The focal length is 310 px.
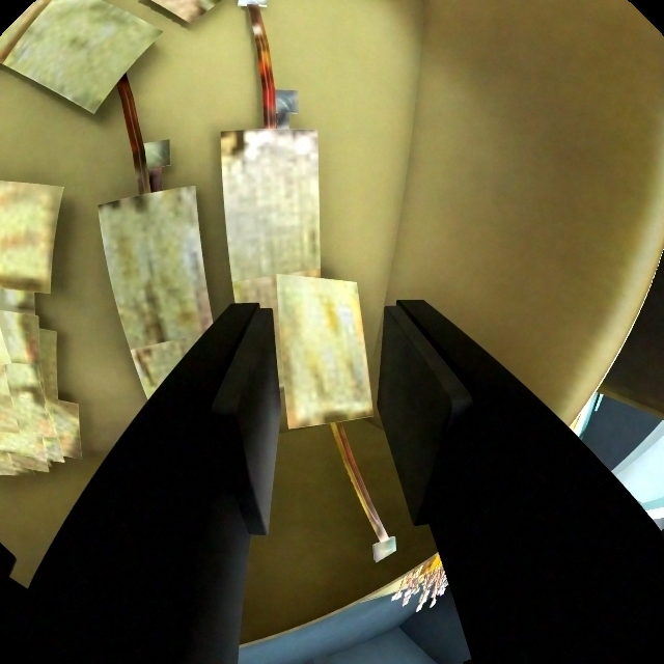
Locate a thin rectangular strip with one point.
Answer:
(151, 230)

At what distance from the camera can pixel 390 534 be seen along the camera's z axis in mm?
74

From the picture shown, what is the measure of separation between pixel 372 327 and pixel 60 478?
0.118 m

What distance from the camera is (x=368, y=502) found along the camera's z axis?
0.069 meters

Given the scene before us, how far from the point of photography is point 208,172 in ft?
0.198

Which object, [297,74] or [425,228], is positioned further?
[425,228]

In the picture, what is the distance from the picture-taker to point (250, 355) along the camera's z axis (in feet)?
0.141

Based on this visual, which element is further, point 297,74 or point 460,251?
point 460,251

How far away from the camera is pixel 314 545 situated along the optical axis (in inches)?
2.70

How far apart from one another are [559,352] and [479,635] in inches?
2.81

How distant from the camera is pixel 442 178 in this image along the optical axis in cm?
7.5

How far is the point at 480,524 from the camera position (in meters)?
0.028

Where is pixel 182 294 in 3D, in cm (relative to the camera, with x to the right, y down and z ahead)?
(-3.5, -0.9, 6.6)

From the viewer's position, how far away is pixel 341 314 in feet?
0.256

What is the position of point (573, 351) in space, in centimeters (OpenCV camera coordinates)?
(6.5, 0.5, 6.5)

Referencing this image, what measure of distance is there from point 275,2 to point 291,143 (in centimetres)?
4.3

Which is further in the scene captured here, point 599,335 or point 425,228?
point 425,228

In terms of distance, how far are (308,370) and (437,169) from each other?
66 millimetres
